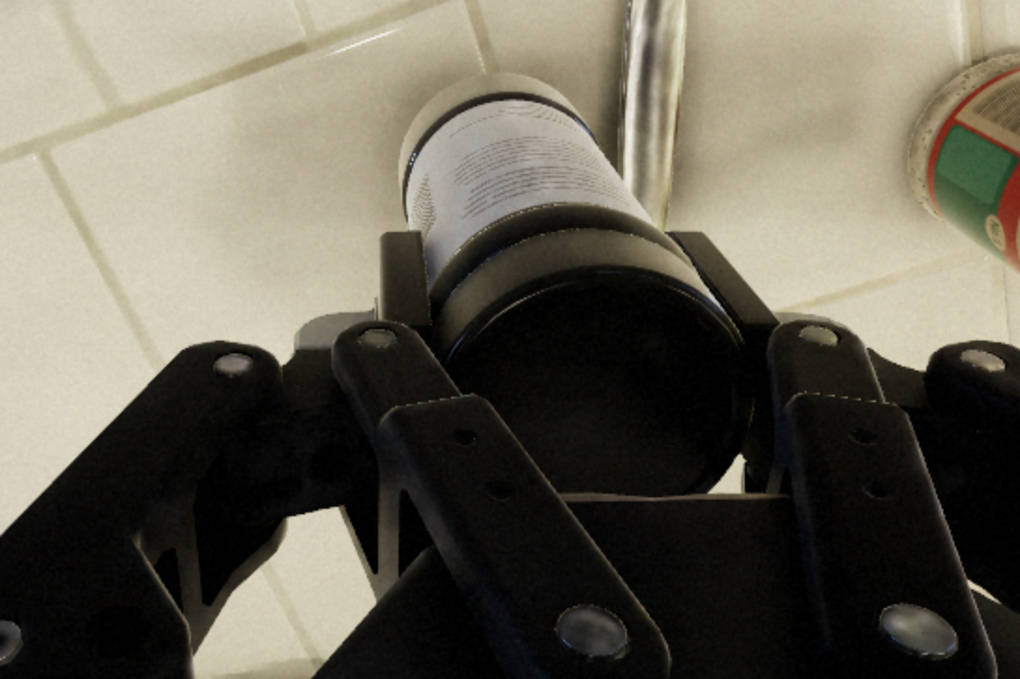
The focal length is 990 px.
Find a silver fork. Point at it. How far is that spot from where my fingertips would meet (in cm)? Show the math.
Where the fingertips would meet: at (536, 275), depth ≈ 17.5 cm
Silver fork: at (667, 0), depth ≈ 22.6 cm
Ahead = object depth − fingertip depth = 22.6 − 17.5 = 5.1 cm
Right of the fingertips ≈ 3.8 cm
Down from the fingertips ≈ -6.3 cm
Distance = √(ahead² + right² + down²) = √(5.1² + 3.8² + (-6.3)²) = 9.0 cm
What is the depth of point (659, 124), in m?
0.236
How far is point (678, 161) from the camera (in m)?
0.247
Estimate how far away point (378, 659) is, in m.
0.083
